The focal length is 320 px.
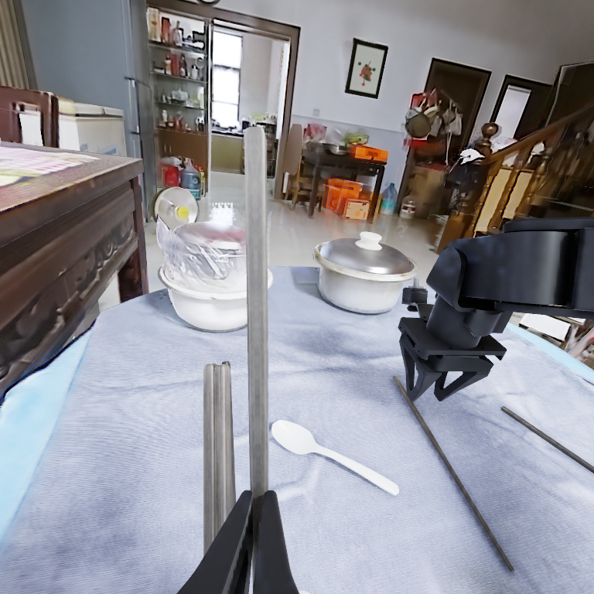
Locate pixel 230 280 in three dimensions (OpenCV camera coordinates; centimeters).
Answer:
(-10.4, -2.6, 50.2)

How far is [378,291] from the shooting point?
647 millimetres

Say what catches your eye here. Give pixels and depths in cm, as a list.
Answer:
- pot lid (397, 263): 64.1 cm
- white plastic spoon (291, 439): 37.2 cm
- chopstick (396, 380): 48.7 cm
- white bowl (199, 305): 50.4 cm
- cooking pot (360, 289): 64.4 cm

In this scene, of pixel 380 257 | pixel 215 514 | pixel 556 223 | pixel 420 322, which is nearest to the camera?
pixel 215 514

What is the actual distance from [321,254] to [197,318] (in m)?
0.298

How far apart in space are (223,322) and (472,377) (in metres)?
0.360

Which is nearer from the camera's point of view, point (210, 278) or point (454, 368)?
point (454, 368)

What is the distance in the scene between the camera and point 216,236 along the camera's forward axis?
504mm

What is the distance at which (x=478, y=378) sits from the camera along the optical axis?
1.217 feet

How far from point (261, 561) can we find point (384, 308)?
631mm

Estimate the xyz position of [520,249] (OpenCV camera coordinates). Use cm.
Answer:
(18.0, -3.8, 26.0)

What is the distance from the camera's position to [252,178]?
0.094 metres

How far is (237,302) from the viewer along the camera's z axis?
1.690 ft

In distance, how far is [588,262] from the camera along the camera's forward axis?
0.237m

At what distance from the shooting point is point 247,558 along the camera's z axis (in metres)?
0.092

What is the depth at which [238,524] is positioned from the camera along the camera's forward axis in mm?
86

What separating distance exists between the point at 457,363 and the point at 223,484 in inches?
11.49

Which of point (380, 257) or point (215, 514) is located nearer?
point (215, 514)
